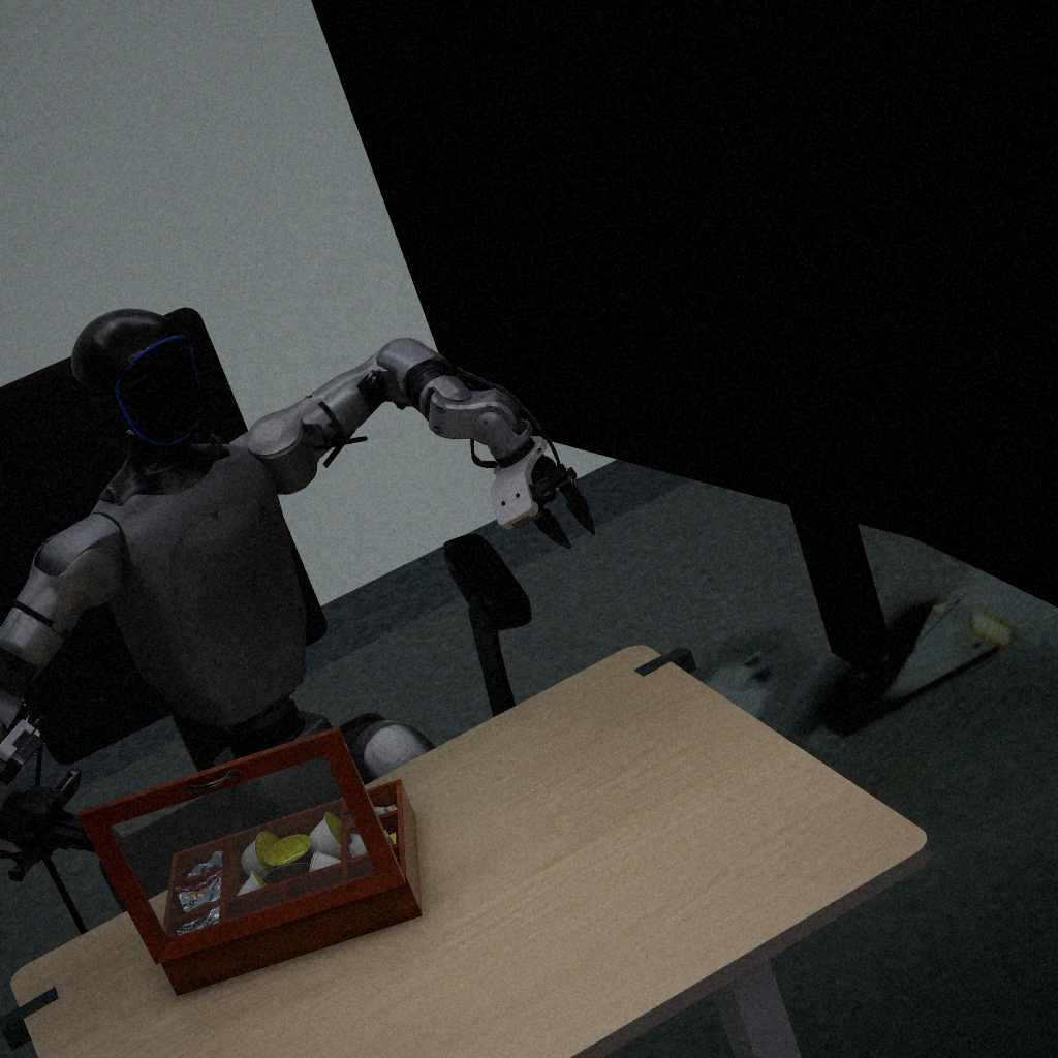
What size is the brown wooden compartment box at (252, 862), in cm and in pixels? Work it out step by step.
True size ≈ 32.2 cm
Edge pixels: (124, 905), (413, 810)
Size in pixels = sqrt((413 - 124)^2 + (905 - 810)^2) = 304 px
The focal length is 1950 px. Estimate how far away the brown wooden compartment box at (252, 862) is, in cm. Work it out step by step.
Distance from the camera = focal length * true size / size in pixels = 1950 * 32.2 / 304 = 206.5 cm
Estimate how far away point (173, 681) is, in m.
2.209
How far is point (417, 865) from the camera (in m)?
2.021
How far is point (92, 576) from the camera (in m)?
2.102
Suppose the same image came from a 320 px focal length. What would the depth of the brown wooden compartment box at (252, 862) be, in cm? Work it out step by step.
Distance from the camera = focal length * true size / size in pixels = 320 * 32.2 / 304 = 33.9 cm
